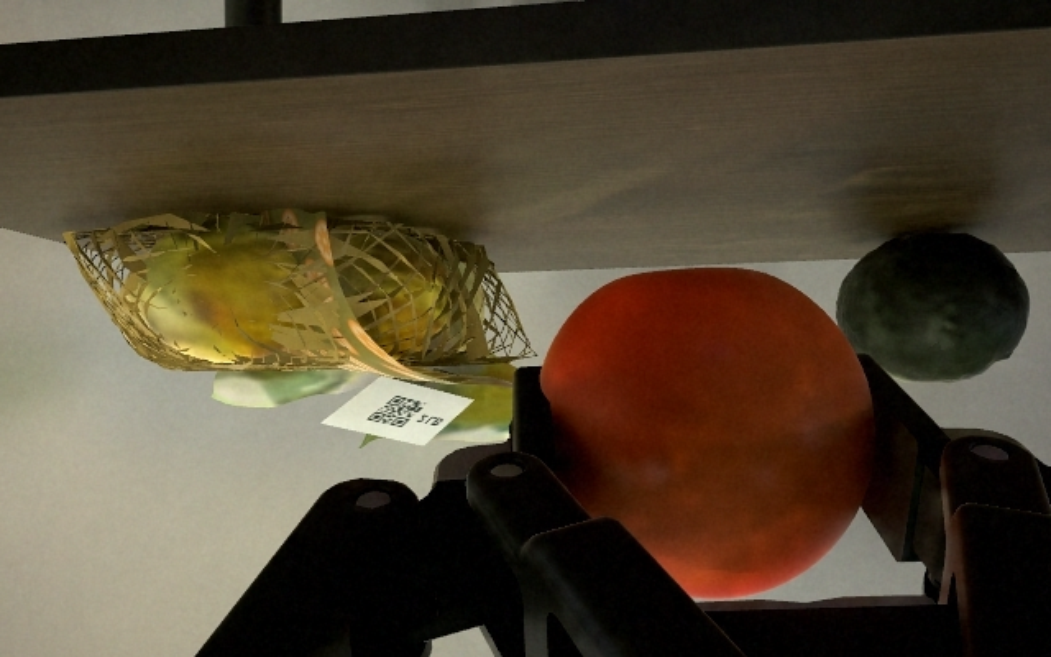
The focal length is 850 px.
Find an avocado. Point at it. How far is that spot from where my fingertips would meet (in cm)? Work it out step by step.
Where the fingertips would meet: pixel (684, 399), depth ≈ 17.0 cm
Avocado: pixel (961, 281), depth ≈ 33.3 cm
Ahead = object depth - fingertip depth = 33.3 - 17.0 = 16.3 cm
Right of the fingertips ≈ 13.8 cm
Down from the fingertips ≈ -3.2 cm
Total distance = sqrt(ahead^2 + right^2 + down^2) = sqrt(16.3^2 + 13.8^2 + (-3.2)^2) = 21.6 cm
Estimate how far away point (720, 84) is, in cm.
17.8
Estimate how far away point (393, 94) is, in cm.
18.0
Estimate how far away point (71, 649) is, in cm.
59.7
